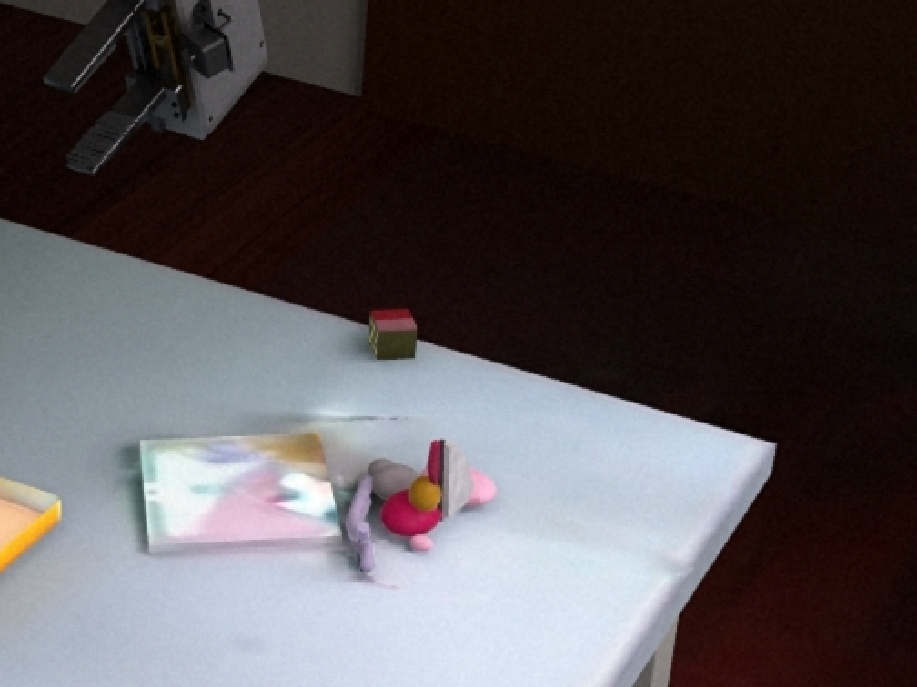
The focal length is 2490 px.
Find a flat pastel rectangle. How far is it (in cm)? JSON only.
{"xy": [268, 493], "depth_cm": 168.8}
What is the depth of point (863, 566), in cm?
308.7
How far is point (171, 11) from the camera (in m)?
1.513
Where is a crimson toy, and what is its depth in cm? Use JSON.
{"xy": [437, 491], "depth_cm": 165.8}
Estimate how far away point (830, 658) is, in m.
2.909
